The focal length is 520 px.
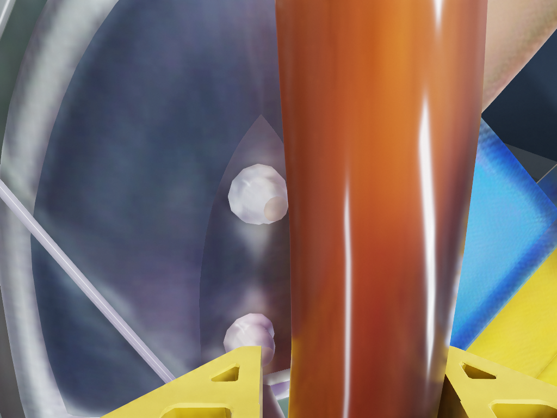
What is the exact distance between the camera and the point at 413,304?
2.93 inches

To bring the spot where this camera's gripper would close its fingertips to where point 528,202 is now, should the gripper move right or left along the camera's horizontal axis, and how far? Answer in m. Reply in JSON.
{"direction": "right", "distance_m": 0.194}

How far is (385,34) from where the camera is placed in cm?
6.2

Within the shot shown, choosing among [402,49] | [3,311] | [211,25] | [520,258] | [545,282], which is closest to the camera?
[402,49]

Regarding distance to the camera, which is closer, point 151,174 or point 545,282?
point 151,174

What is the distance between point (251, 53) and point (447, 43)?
2.28 inches

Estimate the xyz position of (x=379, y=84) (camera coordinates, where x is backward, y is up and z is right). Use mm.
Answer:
(-64, 15, 12)

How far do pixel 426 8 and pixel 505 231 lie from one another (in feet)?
1.34

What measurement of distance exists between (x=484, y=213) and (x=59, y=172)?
0.37 metres

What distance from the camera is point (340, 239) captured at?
0.07 meters

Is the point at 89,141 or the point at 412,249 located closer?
the point at 412,249

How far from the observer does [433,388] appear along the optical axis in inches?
3.24

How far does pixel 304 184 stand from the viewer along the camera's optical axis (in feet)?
0.24

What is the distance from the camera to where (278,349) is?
144 mm

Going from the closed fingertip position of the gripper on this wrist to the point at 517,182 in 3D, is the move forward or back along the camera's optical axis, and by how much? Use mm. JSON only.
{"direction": "forward", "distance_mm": 310}

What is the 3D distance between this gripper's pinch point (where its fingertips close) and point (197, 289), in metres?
0.04

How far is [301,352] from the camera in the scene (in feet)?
0.27

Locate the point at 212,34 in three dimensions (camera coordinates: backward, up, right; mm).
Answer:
(-112, 38, -14)

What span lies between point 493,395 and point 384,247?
3.4cm

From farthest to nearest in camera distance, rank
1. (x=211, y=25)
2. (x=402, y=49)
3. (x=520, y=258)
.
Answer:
1. (x=520, y=258)
2. (x=211, y=25)
3. (x=402, y=49)

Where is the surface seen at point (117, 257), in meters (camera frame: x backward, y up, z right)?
(-0.119, -0.011, -0.037)

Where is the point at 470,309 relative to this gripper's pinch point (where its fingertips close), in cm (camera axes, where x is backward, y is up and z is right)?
(-34.8, -5.8, 15.5)

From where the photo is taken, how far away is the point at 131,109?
11.1 centimetres

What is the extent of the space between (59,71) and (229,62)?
0.04 metres

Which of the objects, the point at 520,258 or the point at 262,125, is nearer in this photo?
the point at 262,125

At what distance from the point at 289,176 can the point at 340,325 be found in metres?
0.02

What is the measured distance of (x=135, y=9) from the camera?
110 millimetres
